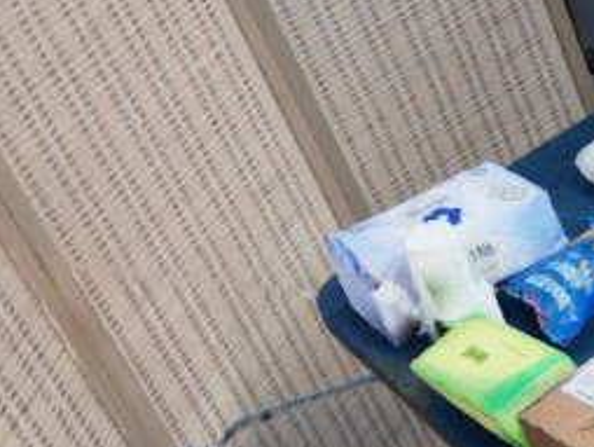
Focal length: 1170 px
I'd like the distance from the camera to the point at <543, 282>. Round it. Reply in plain English. Approximately 114cm.
Please determine whether the point at <520, 202> is closer to the camera than the green tissue pack at <494, 373>. Return a boolean. False
What distance is the point at <377, 246> from the camera at? Round it. Reply in plain English. I'd estimate 120cm.
Would you say the point at <361, 244> sits under 60cm away from the camera? Return a boolean. False
